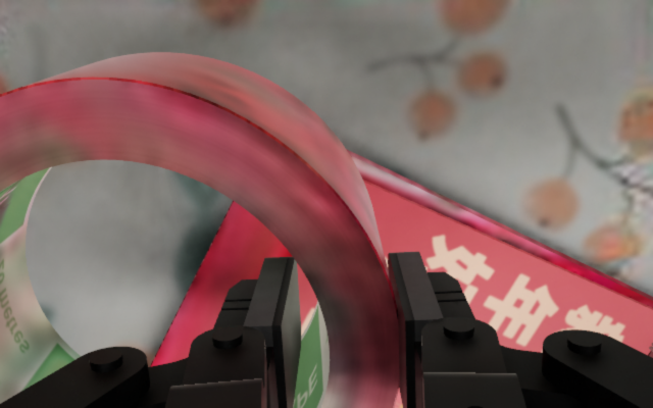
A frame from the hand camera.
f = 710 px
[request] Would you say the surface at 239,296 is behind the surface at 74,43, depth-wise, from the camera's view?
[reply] no
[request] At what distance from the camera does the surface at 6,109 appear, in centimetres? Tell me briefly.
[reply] Roughly 12.5 cm from the viewpoint.
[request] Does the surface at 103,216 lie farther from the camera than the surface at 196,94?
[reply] yes
